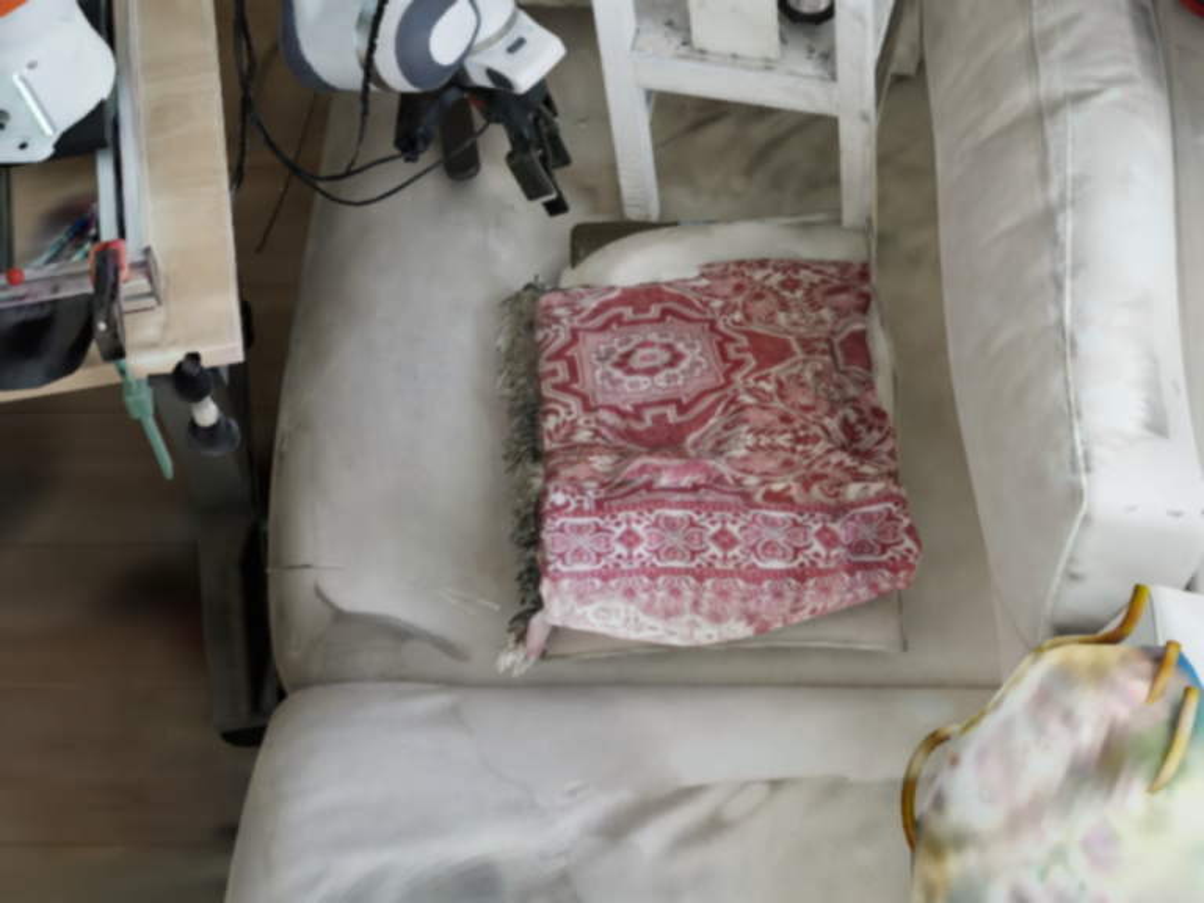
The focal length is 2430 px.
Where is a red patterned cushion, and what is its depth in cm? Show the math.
Position in the image: (696, 507)
Edges: (516, 477), (887, 415)
Apparent size = sqrt((887 - 516)^2 + (477 - 415)^2) = 376 px
Actual size: about 35.7 cm
Depth = focal length * actual size / apparent size = 2430 * 35.7 / 376 = 230.7 cm
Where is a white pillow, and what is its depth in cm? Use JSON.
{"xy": [670, 256], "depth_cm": 241.3}
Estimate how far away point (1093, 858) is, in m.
1.69
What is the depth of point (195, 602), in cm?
279.7
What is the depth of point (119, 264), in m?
2.04
